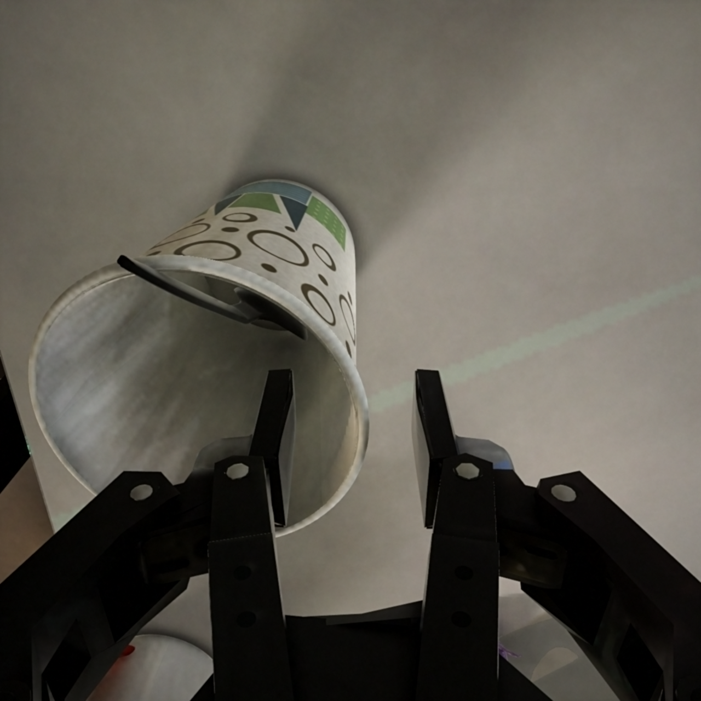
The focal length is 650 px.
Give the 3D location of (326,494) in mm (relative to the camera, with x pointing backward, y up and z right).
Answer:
(-175, -39, -6)

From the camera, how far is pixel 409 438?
0.989 ft

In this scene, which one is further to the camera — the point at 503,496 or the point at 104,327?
the point at 104,327

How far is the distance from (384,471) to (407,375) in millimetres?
57

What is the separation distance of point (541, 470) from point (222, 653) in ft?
0.774

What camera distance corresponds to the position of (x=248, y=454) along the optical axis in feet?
0.462

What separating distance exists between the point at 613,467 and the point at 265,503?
0.728 ft

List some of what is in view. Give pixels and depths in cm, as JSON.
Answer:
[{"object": "black plastic spoon", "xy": [251, 312], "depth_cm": 21.1}]

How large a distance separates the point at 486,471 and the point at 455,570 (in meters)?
0.031

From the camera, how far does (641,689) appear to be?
11.2 centimetres

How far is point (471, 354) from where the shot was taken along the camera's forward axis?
27.5 cm

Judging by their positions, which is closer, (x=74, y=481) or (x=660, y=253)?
(x=660, y=253)

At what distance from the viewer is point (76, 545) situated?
4.52 inches

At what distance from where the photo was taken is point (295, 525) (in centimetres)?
18.0

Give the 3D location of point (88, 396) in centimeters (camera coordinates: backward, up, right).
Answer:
(-18.7, -1.3, -7.6)

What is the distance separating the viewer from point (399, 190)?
24.2cm

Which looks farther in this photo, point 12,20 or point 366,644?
point 12,20

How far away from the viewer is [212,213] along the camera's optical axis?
0.651 ft
